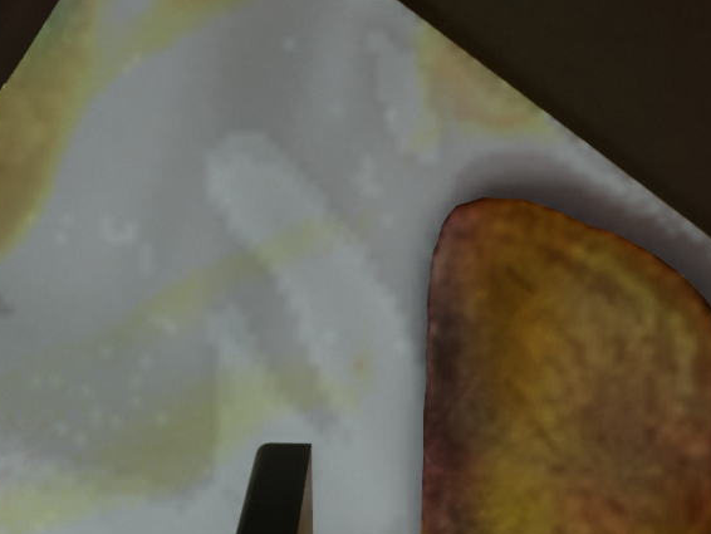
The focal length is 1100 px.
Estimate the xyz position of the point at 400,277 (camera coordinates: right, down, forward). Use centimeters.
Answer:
(0.8, 0.2, 20.5)

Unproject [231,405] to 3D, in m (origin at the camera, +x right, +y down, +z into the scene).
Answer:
(-0.024, 0.027, 0.212)

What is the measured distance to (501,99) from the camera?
0.197 meters

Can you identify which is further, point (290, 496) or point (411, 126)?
point (411, 126)

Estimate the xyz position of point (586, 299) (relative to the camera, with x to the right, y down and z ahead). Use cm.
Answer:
(4.2, 0.6, 19.9)

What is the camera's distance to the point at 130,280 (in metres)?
0.206

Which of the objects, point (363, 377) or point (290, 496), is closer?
point (290, 496)

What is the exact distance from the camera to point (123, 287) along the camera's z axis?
206 millimetres

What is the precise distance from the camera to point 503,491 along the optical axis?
0.209 m

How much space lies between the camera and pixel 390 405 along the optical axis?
21.2cm

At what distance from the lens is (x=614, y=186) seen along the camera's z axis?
0.201 meters

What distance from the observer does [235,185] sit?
0.202m

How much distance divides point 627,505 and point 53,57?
0.135 m

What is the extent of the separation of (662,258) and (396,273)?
50 millimetres

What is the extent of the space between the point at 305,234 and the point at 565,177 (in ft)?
0.161

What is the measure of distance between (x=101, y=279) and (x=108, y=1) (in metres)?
0.050

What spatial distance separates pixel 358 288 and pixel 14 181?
65 millimetres

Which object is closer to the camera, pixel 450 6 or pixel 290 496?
pixel 290 496

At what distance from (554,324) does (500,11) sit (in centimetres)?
5.7

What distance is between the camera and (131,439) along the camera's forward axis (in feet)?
0.699

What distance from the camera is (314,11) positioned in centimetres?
19.4
